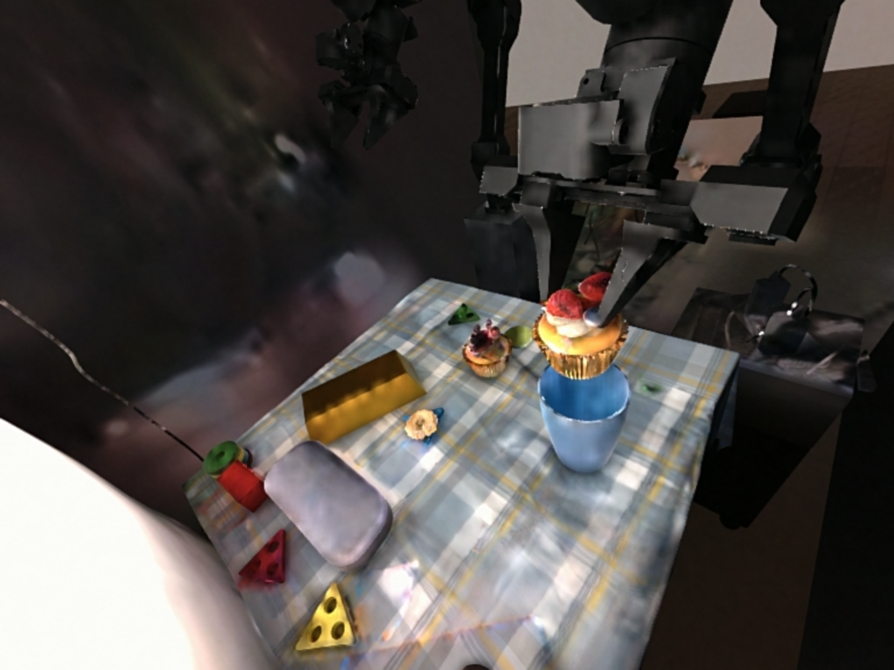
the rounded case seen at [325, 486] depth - 37.9 cm.
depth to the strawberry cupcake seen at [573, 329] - 24.6 cm.
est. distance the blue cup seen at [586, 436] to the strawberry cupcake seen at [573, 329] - 11.0 cm.
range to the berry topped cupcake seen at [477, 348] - 45.3 cm.
